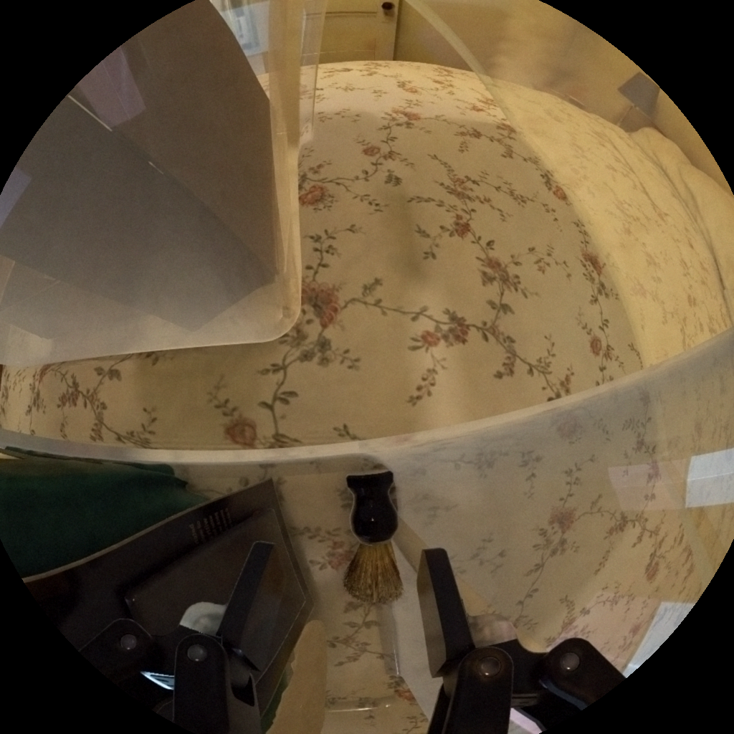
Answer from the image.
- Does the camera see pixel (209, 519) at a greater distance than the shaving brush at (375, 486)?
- no
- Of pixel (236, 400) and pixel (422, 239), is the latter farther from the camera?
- yes
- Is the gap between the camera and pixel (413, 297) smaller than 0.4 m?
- yes
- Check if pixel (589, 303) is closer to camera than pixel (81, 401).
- no
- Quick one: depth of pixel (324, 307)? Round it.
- From the viewpoint of this photo, pixel (324, 307) is 0.23 m away.
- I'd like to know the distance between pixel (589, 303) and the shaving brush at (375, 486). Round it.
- Taking depth into account, pixel (589, 303) and the shaving brush at (375, 486) are 0.29 m apart.
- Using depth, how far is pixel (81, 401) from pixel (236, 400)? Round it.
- The 3D distance between pixel (81, 401) and pixel (236, 400) comes to 0.18 m.
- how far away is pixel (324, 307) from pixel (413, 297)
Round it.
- As the crow flies, pixel (413, 297) to pixel (324, 307) is 0.08 m.
